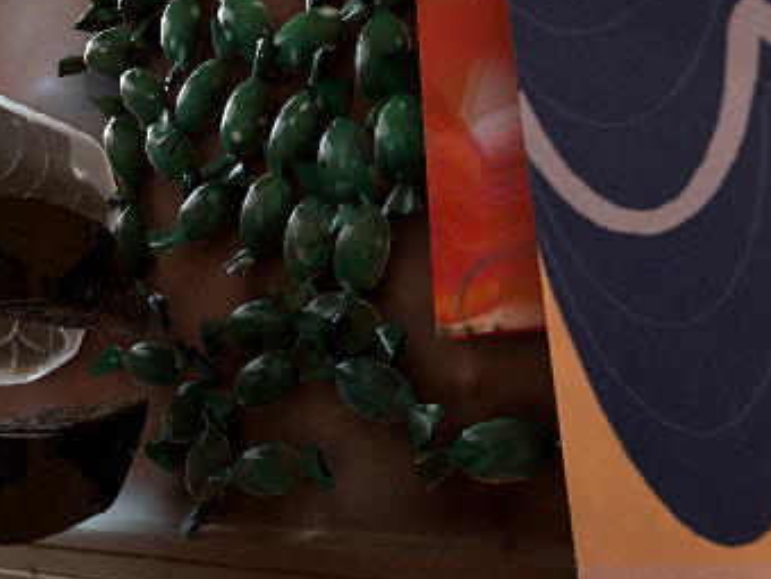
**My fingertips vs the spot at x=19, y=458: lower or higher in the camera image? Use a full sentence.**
The fingertips are higher in the camera image.

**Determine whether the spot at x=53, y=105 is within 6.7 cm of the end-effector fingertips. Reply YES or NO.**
NO

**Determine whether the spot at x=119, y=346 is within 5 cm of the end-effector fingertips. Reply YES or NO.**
YES

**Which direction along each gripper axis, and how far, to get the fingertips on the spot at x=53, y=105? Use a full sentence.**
The hand-frame displacement from the fingertips to the spot at x=53, y=105 is 6.1 cm to the left, 12.0 cm up and 4.1 cm forward.

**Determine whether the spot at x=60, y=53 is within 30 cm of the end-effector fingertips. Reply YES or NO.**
YES

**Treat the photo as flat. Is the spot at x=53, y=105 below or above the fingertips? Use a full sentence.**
The spot at x=53, y=105 appears above the fingertips in the photo.

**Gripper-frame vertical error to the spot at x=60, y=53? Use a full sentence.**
In gripper coordinates, the vertical correction needed to align with the spot at x=60, y=53 is 14.3 cm up.

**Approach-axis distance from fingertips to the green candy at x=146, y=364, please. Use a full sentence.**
Counting only the direction the gripper points, the green candy at x=146, y=364 is ahead of the jaw tips by 0.5 cm.

